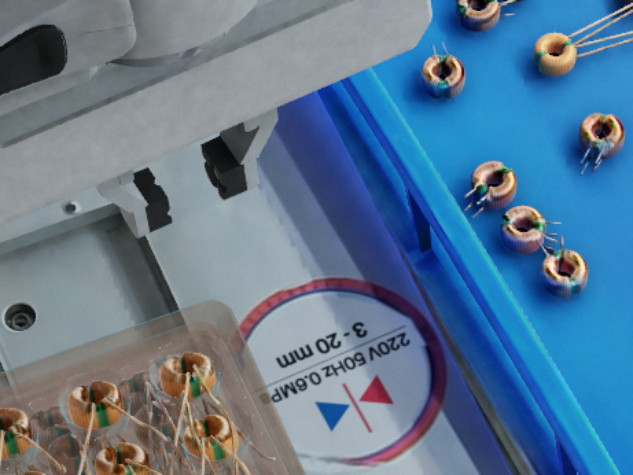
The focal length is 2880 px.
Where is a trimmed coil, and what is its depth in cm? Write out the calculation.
Pixel: (527, 243)
Edge pixels: (524, 253), (533, 208)
Size in the image = sqrt((533 - 524)**2 + (253 - 208)**2) = 46 px
True size ~ 2.2 cm
Depth = focal length * true size / size in the image = 2880 * 2.2 / 46 = 137.7 cm
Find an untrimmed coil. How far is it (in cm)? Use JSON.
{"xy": [129, 453], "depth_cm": 109.0}
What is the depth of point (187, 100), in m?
1.023
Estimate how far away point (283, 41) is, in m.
1.026
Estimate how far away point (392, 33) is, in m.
1.048
